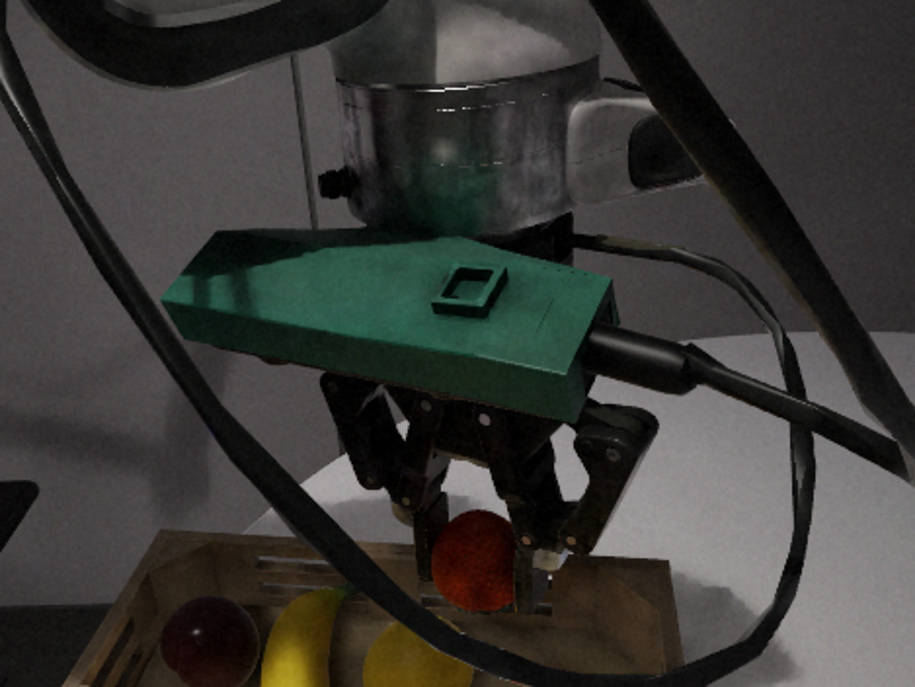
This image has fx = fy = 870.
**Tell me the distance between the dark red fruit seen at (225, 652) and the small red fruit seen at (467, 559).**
Just about 6.4 inches.

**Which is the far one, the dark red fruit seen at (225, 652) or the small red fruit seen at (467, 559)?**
The farther one is the dark red fruit.

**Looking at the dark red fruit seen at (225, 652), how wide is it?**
Somewhere near 2.1 inches.

